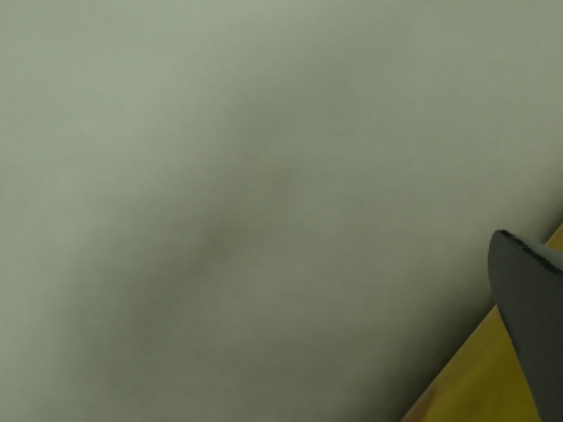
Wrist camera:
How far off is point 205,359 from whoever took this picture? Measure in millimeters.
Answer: ~165 millimeters
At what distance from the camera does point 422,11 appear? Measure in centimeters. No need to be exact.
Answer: ~15 centimeters
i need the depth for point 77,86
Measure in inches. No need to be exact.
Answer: ~6 inches
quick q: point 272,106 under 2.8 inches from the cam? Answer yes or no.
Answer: No
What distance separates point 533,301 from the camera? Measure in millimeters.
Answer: ~70 millimeters
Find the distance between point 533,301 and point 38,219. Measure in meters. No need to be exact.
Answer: ~0.12 meters
